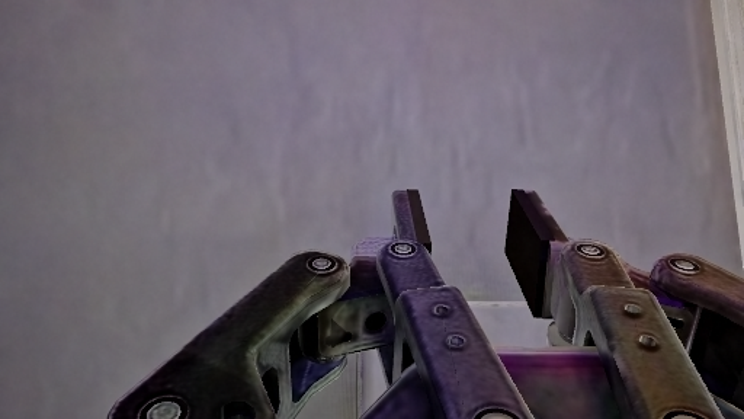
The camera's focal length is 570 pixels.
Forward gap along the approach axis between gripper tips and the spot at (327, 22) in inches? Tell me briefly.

The spot at (327, 22) is 3.6in ahead.

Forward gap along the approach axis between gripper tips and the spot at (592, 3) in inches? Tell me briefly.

The spot at (592, 3) is 4.4in ahead.

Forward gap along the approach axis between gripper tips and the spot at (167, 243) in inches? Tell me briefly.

The spot at (167, 243) is 1.2in ahead.

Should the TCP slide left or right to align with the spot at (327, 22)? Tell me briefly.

Left, that's it.

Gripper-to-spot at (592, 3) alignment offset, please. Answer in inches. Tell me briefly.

Slide 2.9in to the right and 2.1in up.

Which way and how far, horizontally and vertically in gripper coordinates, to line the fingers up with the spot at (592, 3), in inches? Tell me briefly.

Move the gripper 2.9in to the right and 2.1in up.

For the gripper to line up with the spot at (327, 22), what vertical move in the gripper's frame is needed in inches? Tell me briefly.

1.9in up in the wrist view.

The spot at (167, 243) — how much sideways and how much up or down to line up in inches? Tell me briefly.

4.1in to the left and 0.9in down.

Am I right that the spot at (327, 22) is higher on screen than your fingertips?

Yes.

